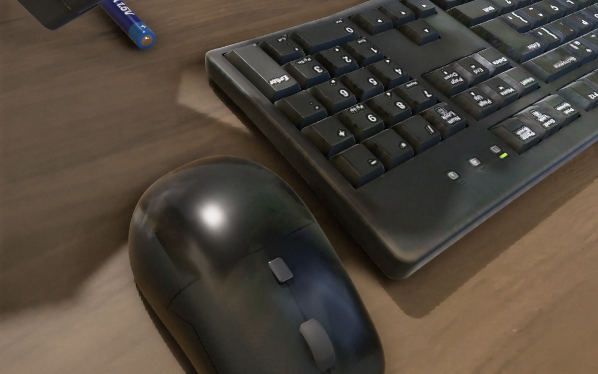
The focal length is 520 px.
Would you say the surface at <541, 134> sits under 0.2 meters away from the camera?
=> No
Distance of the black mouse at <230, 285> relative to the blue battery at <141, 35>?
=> That's roughly 0.158 meters.
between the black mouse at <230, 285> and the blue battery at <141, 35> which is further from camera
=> That would be the blue battery.
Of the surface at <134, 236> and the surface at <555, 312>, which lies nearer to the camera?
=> The surface at <134, 236> is nearer the lens.
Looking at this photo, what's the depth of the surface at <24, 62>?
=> That's 0.242 meters.
